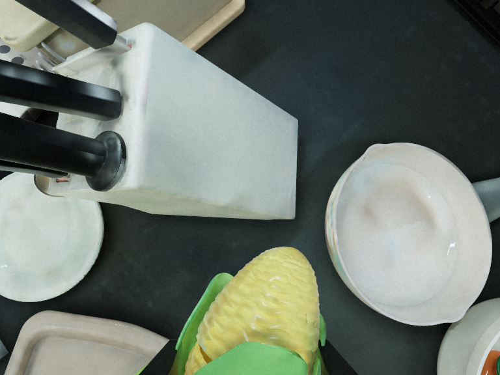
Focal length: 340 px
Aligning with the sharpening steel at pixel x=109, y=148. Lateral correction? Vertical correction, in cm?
left 5.1 cm, up 6.8 cm
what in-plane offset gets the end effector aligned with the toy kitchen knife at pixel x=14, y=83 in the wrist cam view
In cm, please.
left 7.1 cm, up 9.2 cm
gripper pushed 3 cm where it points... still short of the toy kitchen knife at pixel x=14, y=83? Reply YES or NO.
NO
